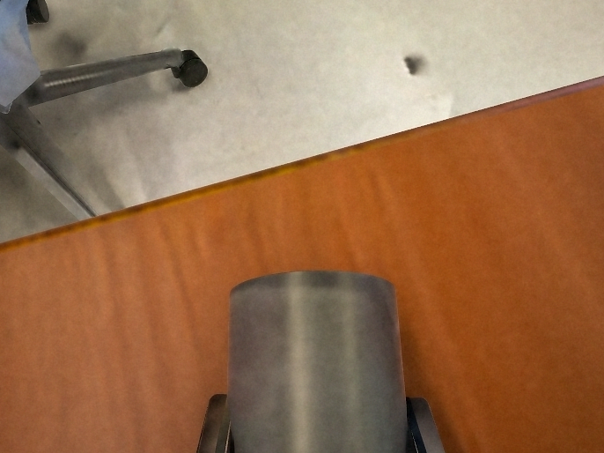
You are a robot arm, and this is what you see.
Tell me the distance from the viewpoint to the surface at (2, 98).
[A] 574 millimetres
[B] 319 millimetres
[C] 1032 millimetres
=> A
Need depth of the surface at (601, 211) from the camera.
[A] 182 millimetres
[B] 113 millimetres
=> A
Not the pixel distance, the real one: how far is the surface at (2, 98) from the surface at (133, 58)?
[A] 463 millimetres
[B] 906 millimetres
=> A
Need depth of the surface at (534, 228) from the camera.
[A] 105 millimetres
[B] 179 millimetres
=> B
Tell me the depth offset from the surface at (544, 196) to the surface at (133, 58).
[A] 814 millimetres
[B] 1533 millimetres
[C] 433 millimetres
=> A
Estimate the distance between the camera and the surface at (447, 279).
[A] 40 millimetres
[B] 65 millimetres
[C] 106 millimetres
[D] 172 millimetres
=> D
Give the depth of the surface at (146, 256) relative to the camera.
[A] 388 millimetres
[B] 578 millimetres
[C] 175 millimetres
[D] 261 millimetres
=> C
